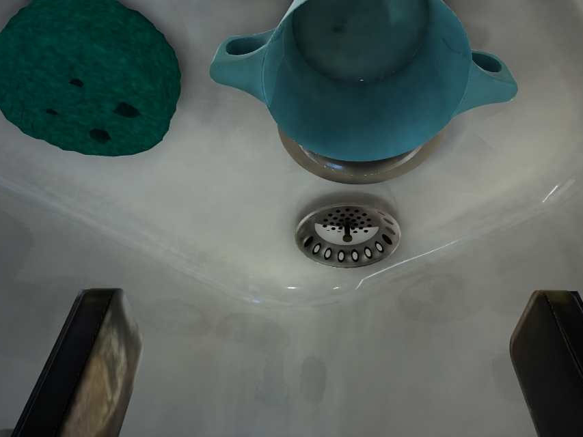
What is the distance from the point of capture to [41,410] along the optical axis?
7.3 cm

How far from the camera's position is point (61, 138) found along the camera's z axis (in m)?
0.29

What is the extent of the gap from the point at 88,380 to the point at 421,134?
20.5 centimetres

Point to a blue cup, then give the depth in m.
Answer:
(348, 61), 0.268 m

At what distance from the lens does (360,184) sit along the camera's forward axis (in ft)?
1.18

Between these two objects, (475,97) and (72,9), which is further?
(72,9)

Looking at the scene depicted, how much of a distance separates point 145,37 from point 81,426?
0.23m

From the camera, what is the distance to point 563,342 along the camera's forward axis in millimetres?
77

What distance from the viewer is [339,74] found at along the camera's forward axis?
27.5cm

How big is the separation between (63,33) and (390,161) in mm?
223

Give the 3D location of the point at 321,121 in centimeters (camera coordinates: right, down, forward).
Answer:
(1.7, -5.4, 25.9)

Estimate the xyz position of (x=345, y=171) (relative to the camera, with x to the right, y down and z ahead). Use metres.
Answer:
(0.041, -0.035, 0.353)

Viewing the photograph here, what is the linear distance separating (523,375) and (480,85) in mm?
155

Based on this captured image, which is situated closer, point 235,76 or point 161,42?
point 235,76

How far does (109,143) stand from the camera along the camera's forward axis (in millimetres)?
291

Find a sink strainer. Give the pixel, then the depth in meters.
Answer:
(364, 258), 0.415 meters

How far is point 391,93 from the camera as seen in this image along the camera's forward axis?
0.27 m

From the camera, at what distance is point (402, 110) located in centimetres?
25.6

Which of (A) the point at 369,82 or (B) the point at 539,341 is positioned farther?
(A) the point at 369,82

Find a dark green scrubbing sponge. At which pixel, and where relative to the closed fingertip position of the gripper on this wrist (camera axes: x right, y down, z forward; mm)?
(114,102), offset (-104, -77, 158)
